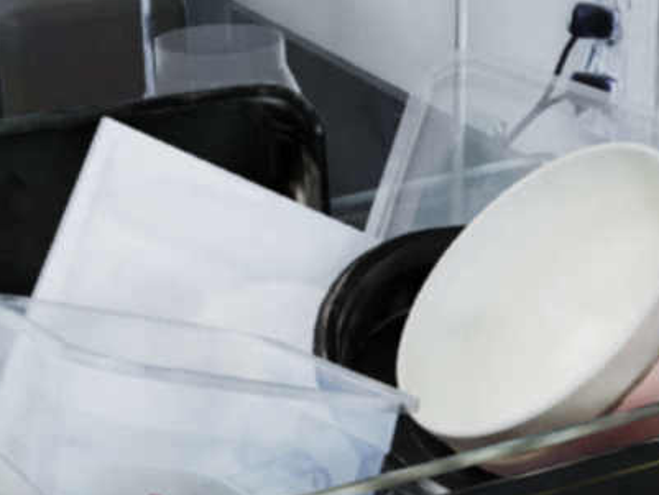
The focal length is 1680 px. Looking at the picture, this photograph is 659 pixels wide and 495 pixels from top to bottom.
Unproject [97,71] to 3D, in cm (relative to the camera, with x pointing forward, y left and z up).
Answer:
(131.9, 18.1, 13.8)

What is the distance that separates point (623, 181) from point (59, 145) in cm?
26.3

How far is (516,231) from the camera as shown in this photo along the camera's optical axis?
0.764 m

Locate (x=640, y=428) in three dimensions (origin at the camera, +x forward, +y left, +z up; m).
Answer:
(0.649, -0.120, -0.070)

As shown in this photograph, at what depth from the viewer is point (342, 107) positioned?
4.650 feet

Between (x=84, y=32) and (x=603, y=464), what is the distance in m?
0.773

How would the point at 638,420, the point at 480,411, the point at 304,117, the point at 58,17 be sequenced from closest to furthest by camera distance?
the point at 638,420 → the point at 480,411 → the point at 304,117 → the point at 58,17

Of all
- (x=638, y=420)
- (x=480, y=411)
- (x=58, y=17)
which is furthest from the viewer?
(x=58, y=17)

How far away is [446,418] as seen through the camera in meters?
0.717

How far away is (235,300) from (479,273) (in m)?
0.111

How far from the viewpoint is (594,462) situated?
0.632 m

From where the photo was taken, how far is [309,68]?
1.472m

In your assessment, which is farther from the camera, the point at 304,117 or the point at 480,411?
the point at 304,117

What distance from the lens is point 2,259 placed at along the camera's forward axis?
31.35 inches

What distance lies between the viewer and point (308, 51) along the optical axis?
4.822ft

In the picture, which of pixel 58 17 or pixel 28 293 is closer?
pixel 28 293

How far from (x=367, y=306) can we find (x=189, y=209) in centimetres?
9.2

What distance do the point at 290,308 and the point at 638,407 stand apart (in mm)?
193

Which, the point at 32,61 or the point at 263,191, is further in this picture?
the point at 32,61

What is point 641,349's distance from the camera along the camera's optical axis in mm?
633

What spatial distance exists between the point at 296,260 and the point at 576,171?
0.441 ft

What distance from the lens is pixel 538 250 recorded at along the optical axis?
0.767 meters

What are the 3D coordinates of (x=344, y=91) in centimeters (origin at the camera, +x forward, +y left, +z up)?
(140.8, -1.2, 13.1)
